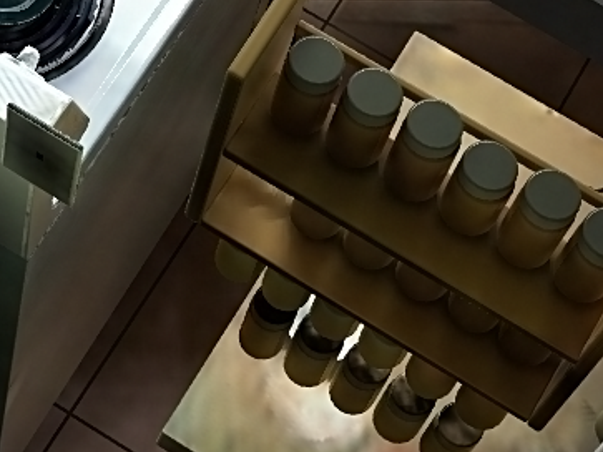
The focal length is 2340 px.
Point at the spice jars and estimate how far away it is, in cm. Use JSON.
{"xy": [434, 143], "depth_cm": 159.8}
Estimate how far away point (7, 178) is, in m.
2.20
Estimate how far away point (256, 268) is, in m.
1.93
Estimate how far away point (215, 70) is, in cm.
287.5
